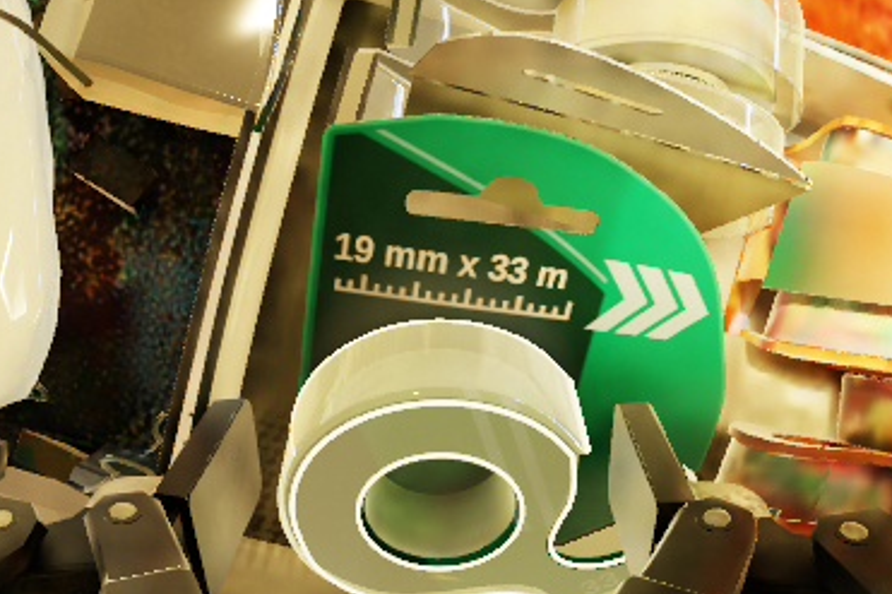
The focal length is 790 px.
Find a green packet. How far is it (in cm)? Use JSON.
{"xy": [455, 316], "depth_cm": 15.3}
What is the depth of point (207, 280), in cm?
14.4
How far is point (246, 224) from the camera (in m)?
0.147
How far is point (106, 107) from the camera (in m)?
0.180
